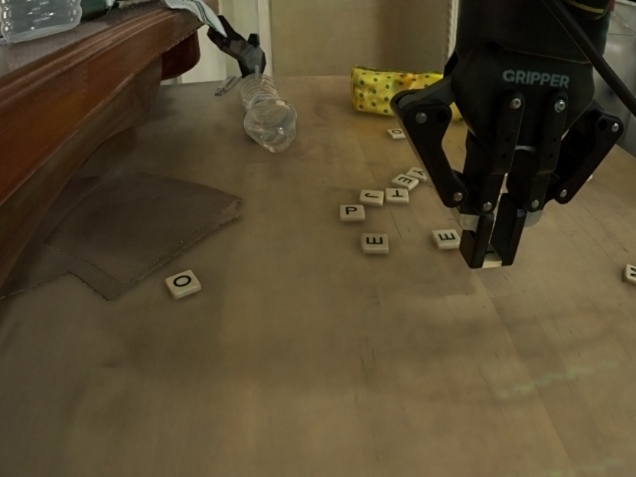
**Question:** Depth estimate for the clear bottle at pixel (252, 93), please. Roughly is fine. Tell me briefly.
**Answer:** Depth: 51 centimeters.

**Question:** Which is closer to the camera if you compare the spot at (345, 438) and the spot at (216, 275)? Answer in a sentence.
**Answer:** It looks like the spot at (345, 438) is nearer.

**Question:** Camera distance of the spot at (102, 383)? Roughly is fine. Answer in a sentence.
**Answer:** The depth is 21 centimeters.

